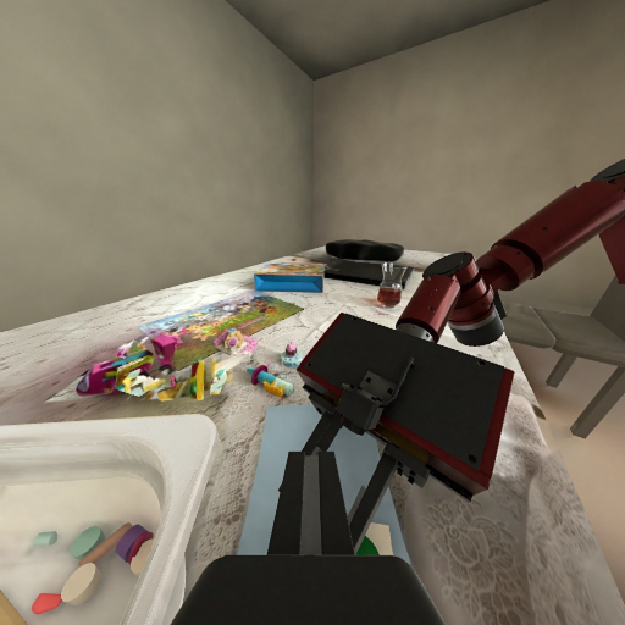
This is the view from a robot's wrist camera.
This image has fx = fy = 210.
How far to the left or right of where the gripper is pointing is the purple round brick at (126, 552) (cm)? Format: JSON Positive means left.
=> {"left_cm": 12.6}
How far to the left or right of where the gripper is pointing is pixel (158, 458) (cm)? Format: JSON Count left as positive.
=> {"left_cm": 9.4}
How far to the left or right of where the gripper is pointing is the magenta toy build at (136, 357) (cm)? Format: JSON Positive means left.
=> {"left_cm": 25.8}
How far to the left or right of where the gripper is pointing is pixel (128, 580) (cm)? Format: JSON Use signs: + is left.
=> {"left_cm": 12.2}
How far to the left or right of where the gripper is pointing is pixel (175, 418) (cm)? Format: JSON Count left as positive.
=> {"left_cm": 9.9}
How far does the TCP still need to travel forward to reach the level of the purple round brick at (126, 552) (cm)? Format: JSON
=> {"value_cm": 5.3}
